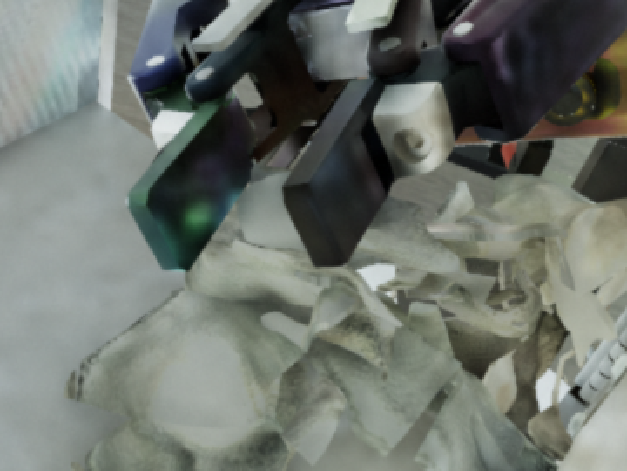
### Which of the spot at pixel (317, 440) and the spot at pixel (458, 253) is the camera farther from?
The spot at pixel (458, 253), by depth.

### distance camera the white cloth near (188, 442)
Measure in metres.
Estimated at 0.228 m.

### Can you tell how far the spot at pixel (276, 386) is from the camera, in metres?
0.226 m from the camera.

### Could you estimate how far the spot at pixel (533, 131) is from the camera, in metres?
0.322 m from the camera.

